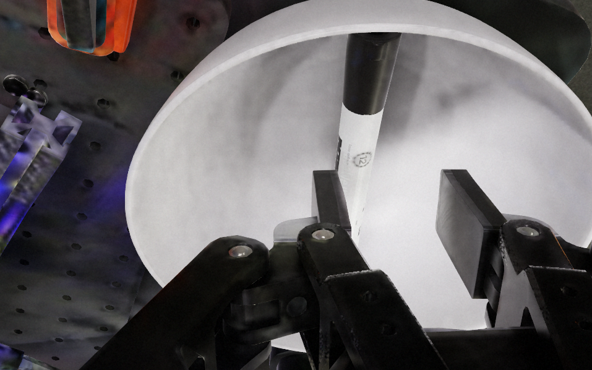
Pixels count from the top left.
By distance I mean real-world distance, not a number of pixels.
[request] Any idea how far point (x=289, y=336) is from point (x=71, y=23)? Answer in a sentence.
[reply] A straight line from point (x=289, y=336) to point (x=71, y=23) would be 164 millimetres long.
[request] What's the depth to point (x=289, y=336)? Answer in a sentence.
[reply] From the lens, point (x=289, y=336) is about 267 millimetres away.
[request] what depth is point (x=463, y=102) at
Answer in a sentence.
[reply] The distance from the camera to point (x=463, y=102) is 237 millimetres.
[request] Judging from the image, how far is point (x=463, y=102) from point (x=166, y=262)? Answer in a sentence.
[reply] Point (x=463, y=102) and point (x=166, y=262) are 140 millimetres apart.
